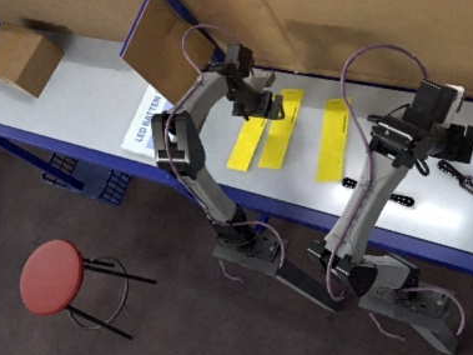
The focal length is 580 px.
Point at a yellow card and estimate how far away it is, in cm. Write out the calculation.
Position in the image: (282, 130)
Endpoints: (269, 167), (293, 88)
Apparent size = sqrt((293 - 269)^2 + (167 - 88)^2) = 83 px
Real size: about 25.2 cm
Depth = focal length * real size / apparent size = 580 * 25.2 / 83 = 176.1 cm
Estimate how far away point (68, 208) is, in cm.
297.5
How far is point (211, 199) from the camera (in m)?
1.371
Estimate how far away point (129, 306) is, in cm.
265.0
